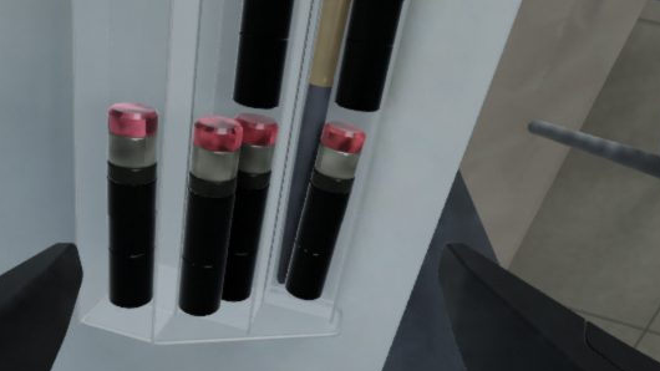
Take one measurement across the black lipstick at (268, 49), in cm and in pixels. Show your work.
True span ≈ 1.8 cm
Edge pixels: (238, 44), (287, 52)
Span in pixels = √((287 − 238)² + (52 − 44)²) = 50 px
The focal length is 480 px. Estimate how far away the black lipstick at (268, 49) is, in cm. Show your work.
Depth = focal length × true span / span in pixels = 480 × 1.8 / 50 = 17.3 cm
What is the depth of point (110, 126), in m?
0.167
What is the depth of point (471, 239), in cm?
62.0
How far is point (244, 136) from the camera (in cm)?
18.1
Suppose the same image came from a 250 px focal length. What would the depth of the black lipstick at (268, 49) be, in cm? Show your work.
Depth = focal length × true span / span in pixels = 250 × 1.8 / 50 = 9.0 cm
